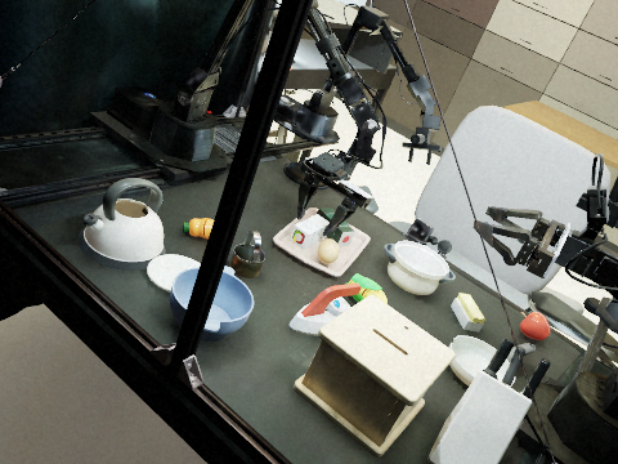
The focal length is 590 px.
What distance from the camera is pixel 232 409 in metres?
0.75

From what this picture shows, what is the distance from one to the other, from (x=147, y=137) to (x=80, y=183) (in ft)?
0.79

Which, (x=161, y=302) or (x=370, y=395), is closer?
(x=370, y=395)

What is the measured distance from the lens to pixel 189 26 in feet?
4.35

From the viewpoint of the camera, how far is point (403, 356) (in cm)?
77.5

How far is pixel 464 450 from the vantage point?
749mm

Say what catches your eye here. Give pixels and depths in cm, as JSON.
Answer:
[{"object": "white round kettle", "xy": [128, 228], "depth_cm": 89.4}, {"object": "red toy vegetable", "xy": [541, 331], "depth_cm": 112.5}, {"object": "beige wooden box", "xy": [389, 361], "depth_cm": 75.6}, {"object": "white knife block", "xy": [484, 441], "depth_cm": 74.6}, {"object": "round container", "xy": [238, 254], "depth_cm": 103.1}, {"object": "white pot", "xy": [426, 277], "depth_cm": 111.0}]

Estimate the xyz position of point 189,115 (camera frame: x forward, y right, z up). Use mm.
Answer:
(1186, -241, 236)

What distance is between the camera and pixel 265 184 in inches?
52.26

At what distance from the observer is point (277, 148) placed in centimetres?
148.2

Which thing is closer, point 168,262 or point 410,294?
point 168,262

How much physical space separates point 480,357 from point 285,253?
40.0 cm

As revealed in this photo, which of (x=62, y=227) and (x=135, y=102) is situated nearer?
(x=62, y=227)

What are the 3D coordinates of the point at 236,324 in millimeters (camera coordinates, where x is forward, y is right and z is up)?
(816, -101, -128)

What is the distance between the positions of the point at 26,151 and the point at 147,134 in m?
0.24

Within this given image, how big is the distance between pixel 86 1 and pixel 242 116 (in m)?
0.56

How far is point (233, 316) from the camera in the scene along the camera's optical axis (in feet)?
2.91

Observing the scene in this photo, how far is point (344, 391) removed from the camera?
30.36 inches
